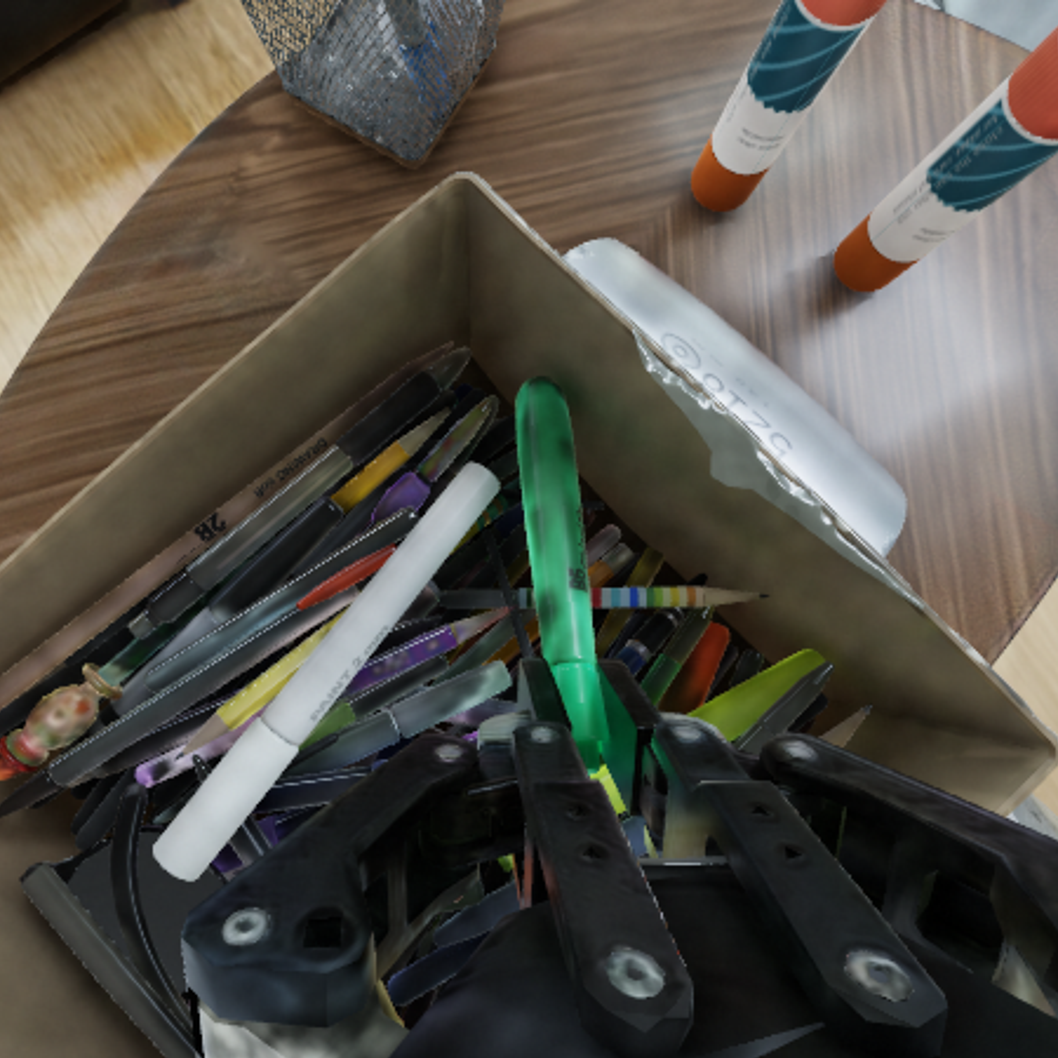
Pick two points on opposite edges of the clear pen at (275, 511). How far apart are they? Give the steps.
Physical size ≈ 14.0 cm
Opposite edges: (133, 632), (469, 349)
Size in pixels = √((469 - 133)² + (632 - 349)²) = 439 px
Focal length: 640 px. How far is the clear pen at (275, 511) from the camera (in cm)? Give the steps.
Distance = focal length × physical size / size in pixels = 640 × 14.0 / 439 = 20.4 cm
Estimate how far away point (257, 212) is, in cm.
27.6
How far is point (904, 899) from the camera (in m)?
0.102
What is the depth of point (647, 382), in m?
0.168
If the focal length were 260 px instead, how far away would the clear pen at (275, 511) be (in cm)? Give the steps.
Distance = focal length × physical size / size in pixels = 260 × 14.0 / 439 = 8.3 cm
